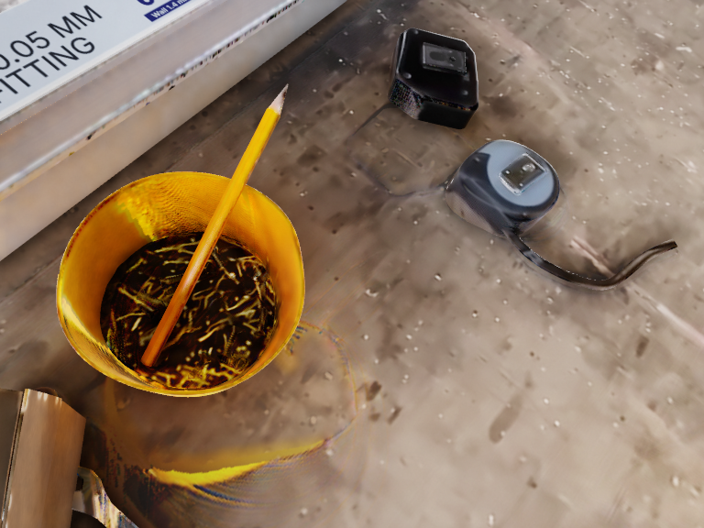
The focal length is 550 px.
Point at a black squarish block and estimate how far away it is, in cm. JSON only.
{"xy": [448, 70], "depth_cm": 44.0}
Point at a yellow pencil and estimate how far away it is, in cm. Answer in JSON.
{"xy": [241, 179], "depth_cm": 28.4}
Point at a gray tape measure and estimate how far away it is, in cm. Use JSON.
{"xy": [509, 176], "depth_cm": 40.0}
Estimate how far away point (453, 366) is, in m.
0.371
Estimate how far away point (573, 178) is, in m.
0.461
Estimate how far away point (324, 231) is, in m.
0.392
